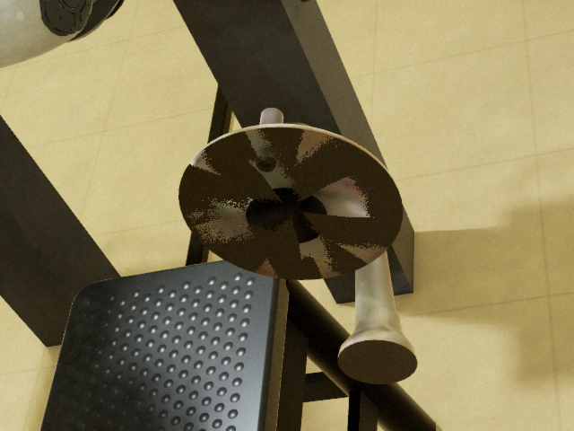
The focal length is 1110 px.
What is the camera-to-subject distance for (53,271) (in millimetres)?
1872

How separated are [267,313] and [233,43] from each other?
0.39 m

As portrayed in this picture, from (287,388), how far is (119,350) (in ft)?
0.67

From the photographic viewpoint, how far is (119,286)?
1.38 metres

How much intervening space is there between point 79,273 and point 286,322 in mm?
700

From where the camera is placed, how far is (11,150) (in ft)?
5.91

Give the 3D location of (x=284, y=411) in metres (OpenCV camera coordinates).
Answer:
(-0.003, 0.225, 1.280)

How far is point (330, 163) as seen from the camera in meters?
0.70

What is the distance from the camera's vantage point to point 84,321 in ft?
4.49

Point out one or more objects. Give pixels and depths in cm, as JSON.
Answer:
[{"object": "metal bathroom fixture", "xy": [373, 359], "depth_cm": 86.1}, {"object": "shower valve", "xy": [218, 166], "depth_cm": 71.0}]

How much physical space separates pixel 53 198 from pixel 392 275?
59.1cm

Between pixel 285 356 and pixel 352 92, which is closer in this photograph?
pixel 285 356

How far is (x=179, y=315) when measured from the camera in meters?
1.32

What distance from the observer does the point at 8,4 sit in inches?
32.40

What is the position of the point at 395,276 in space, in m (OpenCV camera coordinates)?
(0.176, 0.098, 1.802)

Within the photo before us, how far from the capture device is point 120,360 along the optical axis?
1.30m

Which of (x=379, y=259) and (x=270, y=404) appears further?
(x=270, y=404)

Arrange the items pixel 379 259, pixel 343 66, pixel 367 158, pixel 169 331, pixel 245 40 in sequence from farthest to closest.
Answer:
pixel 343 66, pixel 245 40, pixel 169 331, pixel 379 259, pixel 367 158
